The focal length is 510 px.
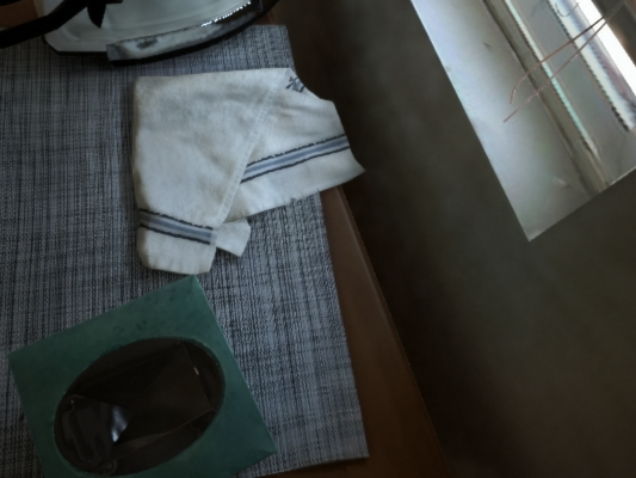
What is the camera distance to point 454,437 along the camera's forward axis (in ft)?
1.848

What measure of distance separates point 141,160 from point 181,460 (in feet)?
0.933

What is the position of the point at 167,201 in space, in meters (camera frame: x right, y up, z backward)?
(-0.134, 0.033, -0.449)

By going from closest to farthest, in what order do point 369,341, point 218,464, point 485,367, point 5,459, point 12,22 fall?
point 218,464
point 5,459
point 369,341
point 485,367
point 12,22

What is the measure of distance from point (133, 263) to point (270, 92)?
0.714 ft

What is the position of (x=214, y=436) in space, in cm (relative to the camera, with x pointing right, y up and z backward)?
(-5.6, -10.6, -27.2)

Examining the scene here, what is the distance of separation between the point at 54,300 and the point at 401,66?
0.375 metres

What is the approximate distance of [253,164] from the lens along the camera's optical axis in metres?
0.481

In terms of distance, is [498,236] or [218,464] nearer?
[218,464]

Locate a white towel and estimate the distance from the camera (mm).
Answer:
[235, 160], 478 mm

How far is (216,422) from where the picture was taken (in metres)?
0.274

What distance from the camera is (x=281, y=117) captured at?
1.660ft

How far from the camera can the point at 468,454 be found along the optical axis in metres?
0.540

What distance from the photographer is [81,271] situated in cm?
41.9

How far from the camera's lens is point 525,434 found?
433 mm

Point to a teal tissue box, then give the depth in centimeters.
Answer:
(131,374), 28.1 centimeters

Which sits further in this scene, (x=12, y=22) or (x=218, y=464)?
(x=12, y=22)

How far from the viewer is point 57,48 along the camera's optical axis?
46.3cm

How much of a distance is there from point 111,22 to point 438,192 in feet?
1.123
